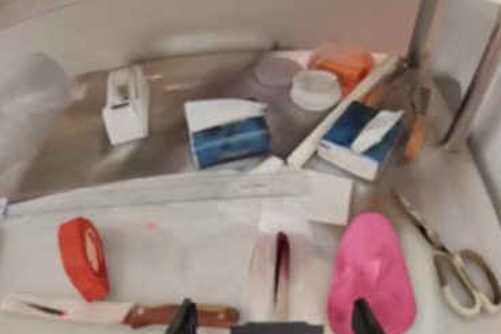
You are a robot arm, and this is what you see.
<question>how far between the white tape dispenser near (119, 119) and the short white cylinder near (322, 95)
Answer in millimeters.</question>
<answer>316</answer>
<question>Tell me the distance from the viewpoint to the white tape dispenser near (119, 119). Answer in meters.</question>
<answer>0.463</answer>
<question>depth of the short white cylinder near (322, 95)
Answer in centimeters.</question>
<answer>49.7</answer>
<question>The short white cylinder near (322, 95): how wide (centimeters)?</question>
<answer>8.2</answer>
